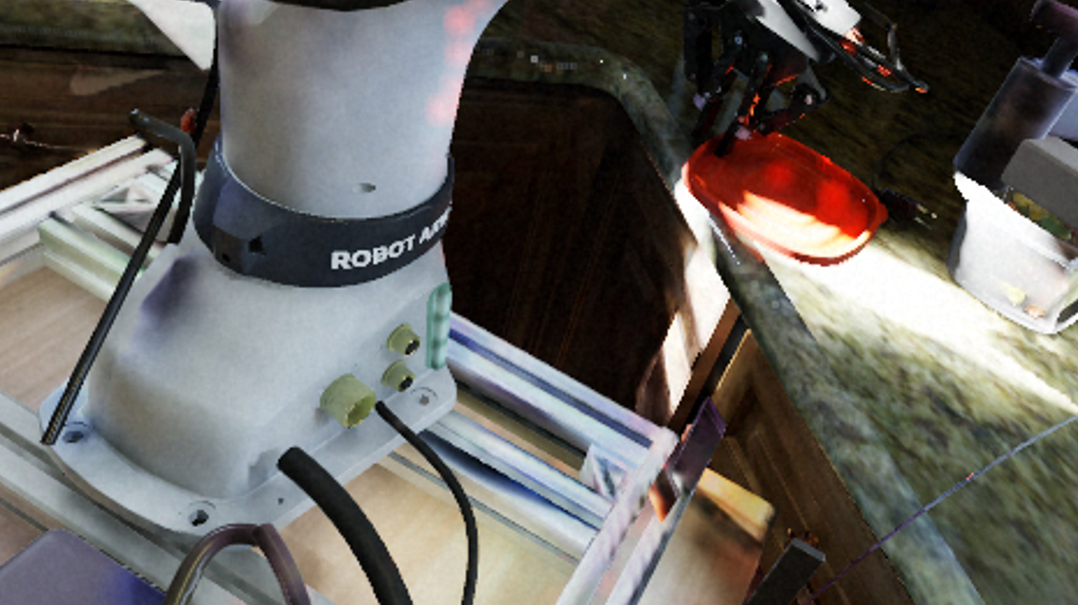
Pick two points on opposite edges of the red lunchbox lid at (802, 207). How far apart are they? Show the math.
True span ≈ 16.0 cm
Opposite edges: (702, 145), (866, 247)
Apparent span = √((866 - 702)² + (247 - 145)²) = 193 px
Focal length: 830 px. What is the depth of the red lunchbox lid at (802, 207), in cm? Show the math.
Distance from the camera = focal length · true span / apparent span = 830 · 16.0 / 193 = 68.8 cm
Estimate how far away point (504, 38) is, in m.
0.758
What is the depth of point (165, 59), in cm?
69.0
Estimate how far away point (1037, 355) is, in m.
0.632
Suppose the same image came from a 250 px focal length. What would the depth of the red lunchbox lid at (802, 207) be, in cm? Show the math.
Distance from the camera = focal length · true span / apparent span = 250 · 16.0 / 193 = 20.7 cm
